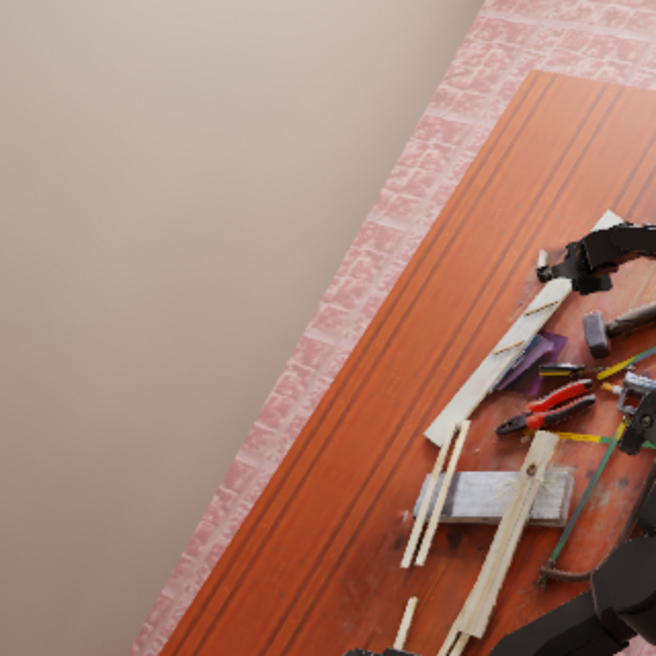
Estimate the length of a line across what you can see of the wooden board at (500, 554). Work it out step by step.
Physical span ≈ 39.8 cm
Opposite edges: (469, 635), (549, 432)
Span in the image = √((549 − 469)² + (635 − 432)²) = 218 px
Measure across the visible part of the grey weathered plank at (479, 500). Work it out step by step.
Physical span ≈ 10.1 cm
Opposite edges: (479, 471), (479, 524)
Span in the image = 524 − 471 = 53 px
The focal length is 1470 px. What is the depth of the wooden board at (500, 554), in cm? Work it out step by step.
Distance = focal length × physical span / span in the image = 1470 × 39.8 / 218 = 268.4 cm
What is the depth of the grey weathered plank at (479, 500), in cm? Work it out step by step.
Distance = focal length × physical span / span in the image = 1470 × 10.1 / 53 = 280.1 cm
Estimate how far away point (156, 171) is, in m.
3.71
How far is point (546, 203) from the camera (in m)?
3.12
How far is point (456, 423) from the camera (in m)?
2.83
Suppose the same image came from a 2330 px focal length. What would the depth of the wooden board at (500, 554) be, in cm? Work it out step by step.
Distance = focal length × physical span / span in the image = 2330 × 39.8 / 218 = 425.4 cm
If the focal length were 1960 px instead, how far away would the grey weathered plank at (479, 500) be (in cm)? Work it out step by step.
Distance = focal length × physical span / span in the image = 1960 × 10.1 / 53 = 373.5 cm
